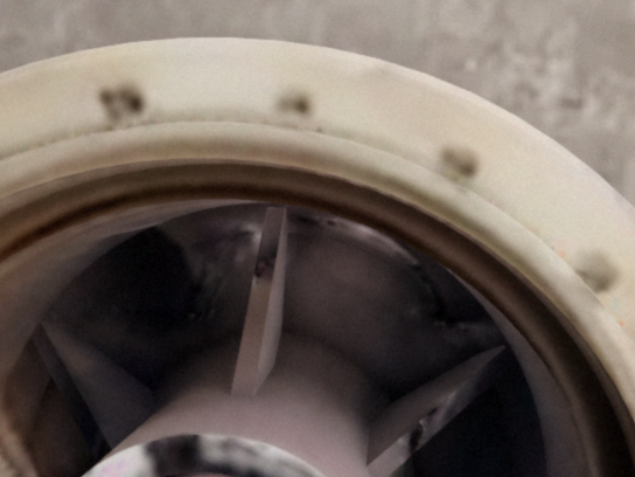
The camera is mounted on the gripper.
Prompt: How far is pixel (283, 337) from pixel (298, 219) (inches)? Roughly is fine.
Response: 1 inch

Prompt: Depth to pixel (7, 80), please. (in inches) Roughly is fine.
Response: 5 inches

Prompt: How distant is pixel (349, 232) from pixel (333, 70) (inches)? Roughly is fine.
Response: 3 inches

